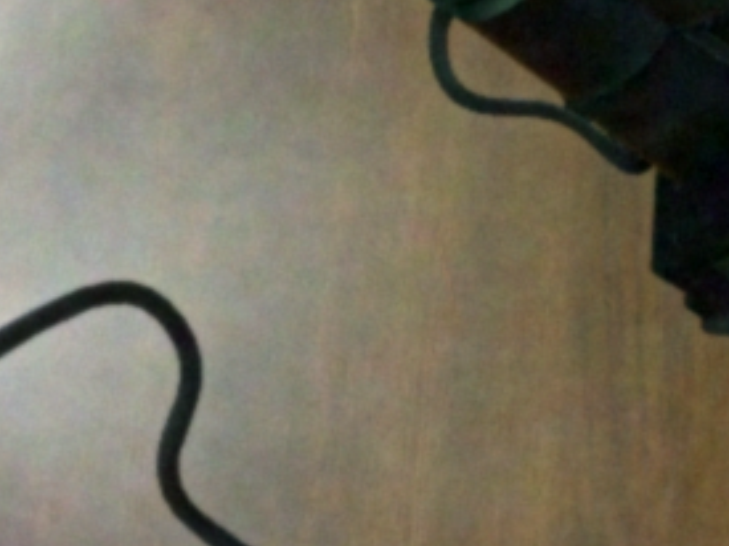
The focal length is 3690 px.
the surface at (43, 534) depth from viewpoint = 137 centimeters
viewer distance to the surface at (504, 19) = 111 centimeters
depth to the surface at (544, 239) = 146 centimeters
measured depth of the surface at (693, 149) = 115 centimeters
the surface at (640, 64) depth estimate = 113 centimeters
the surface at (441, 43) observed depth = 115 centimeters
